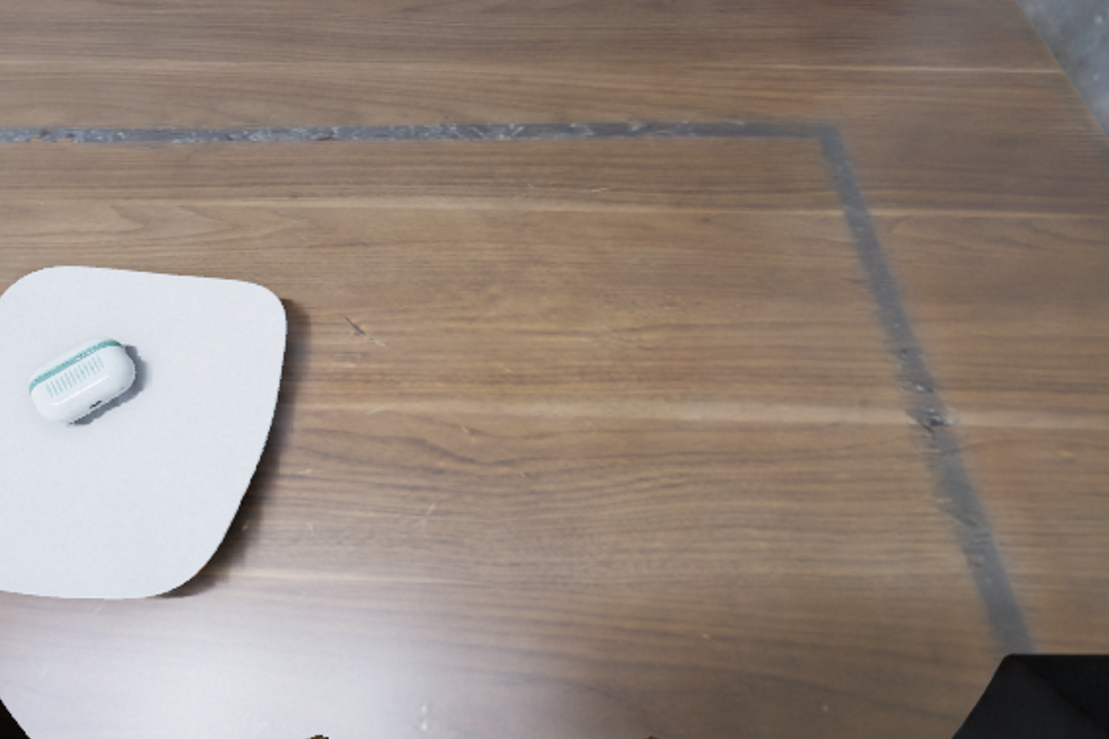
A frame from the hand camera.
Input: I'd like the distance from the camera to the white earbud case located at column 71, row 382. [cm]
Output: roughly 37.3 cm
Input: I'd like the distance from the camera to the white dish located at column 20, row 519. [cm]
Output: roughly 35.1 cm
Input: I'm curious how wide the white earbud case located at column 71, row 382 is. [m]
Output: roughly 0.042 m
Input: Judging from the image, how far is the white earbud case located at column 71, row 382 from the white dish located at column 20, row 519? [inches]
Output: roughly 3.3 in
